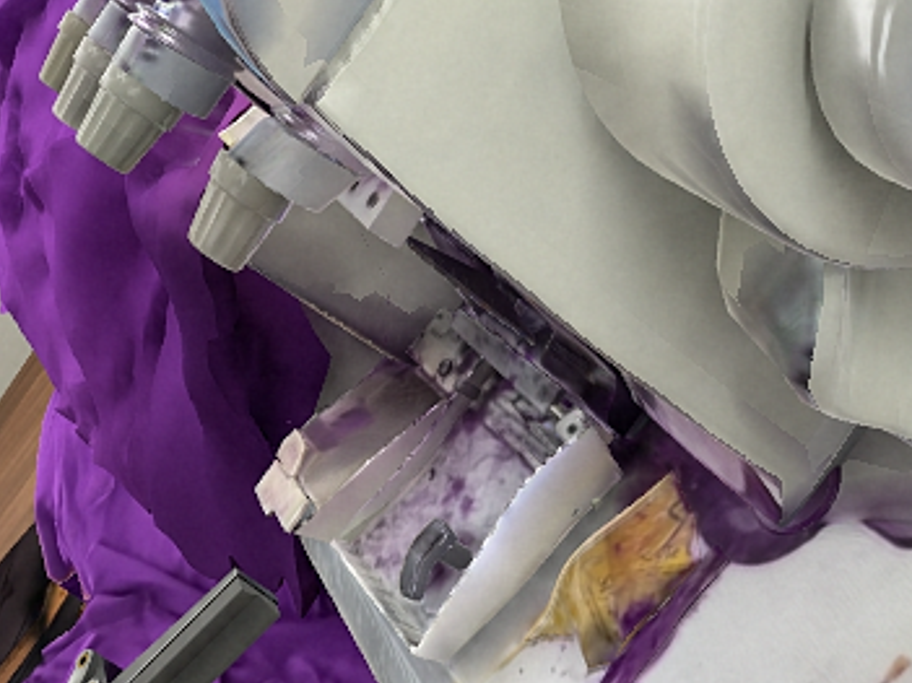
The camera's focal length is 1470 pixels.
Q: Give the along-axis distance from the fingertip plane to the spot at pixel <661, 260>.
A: Still 186mm.
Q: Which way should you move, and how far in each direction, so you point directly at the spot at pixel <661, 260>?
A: Go 71mm to the right and 88mm down.
